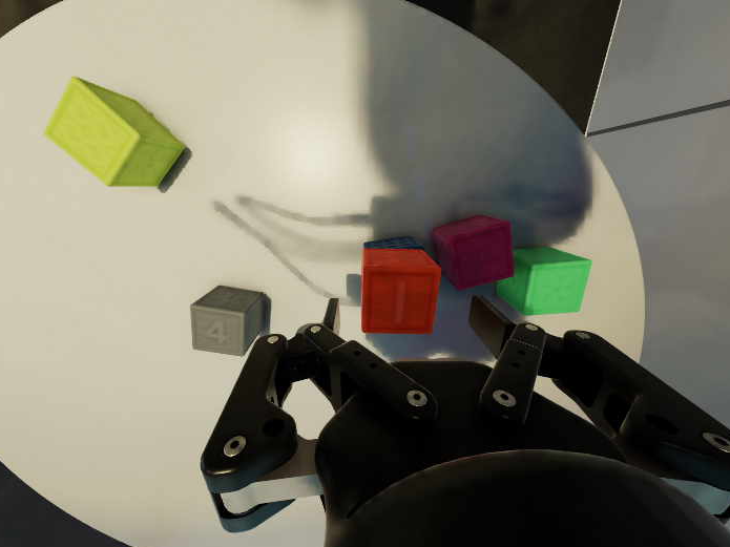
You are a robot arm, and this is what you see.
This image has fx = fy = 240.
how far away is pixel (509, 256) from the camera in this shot 22 cm
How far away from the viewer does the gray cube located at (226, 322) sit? 24 cm
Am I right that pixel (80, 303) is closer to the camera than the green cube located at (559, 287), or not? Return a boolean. false
